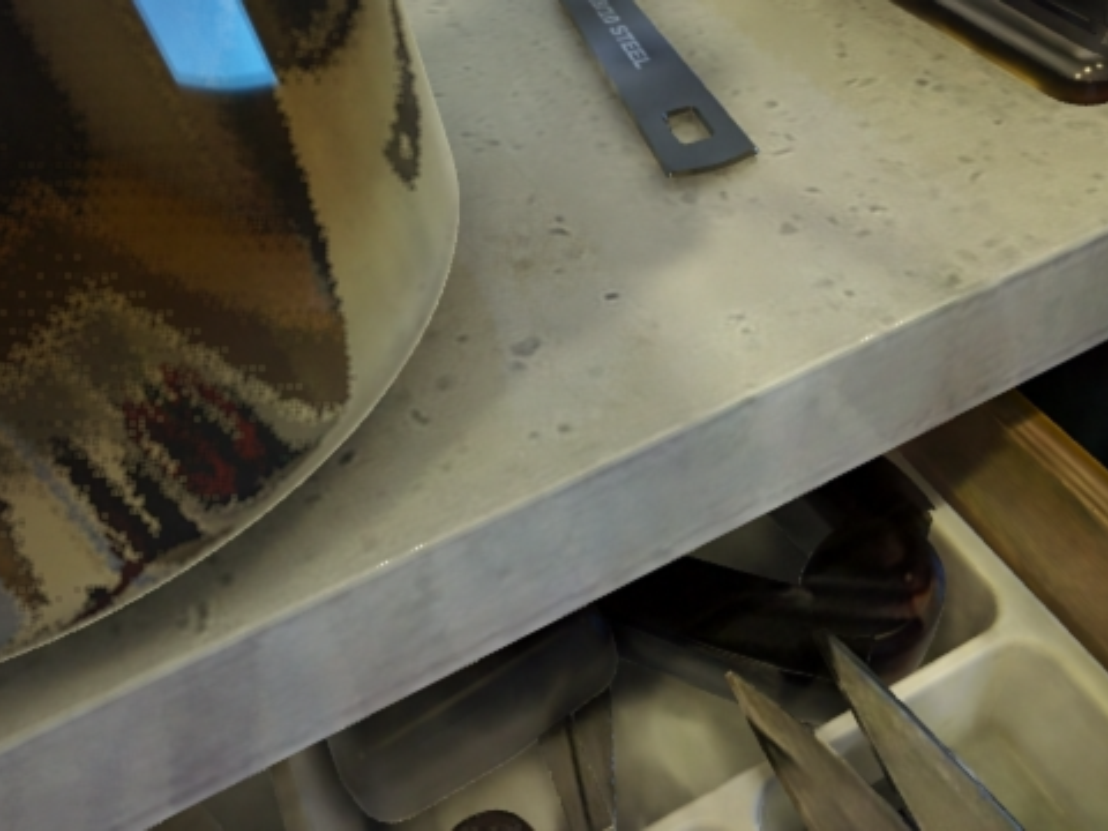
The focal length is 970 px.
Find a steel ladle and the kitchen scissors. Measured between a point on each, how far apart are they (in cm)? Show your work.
Steel ladle: at (615, 26), depth ≈ 24.4 cm
Kitchen scissors: at (822, 783), depth ≈ 22.3 cm
Difference across the image ≈ 18.9 cm
Depth difference = 24.4 - 22.3 = 2.1 cm
Distance = √(difference across the image² + depth difference²) = √(18.9² + 2.1²) = 19.0 cm
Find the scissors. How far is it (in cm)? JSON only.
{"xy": [952, 795], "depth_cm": 22.6}
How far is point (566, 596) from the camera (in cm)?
17.5
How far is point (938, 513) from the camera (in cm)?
27.7
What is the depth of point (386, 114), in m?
0.135
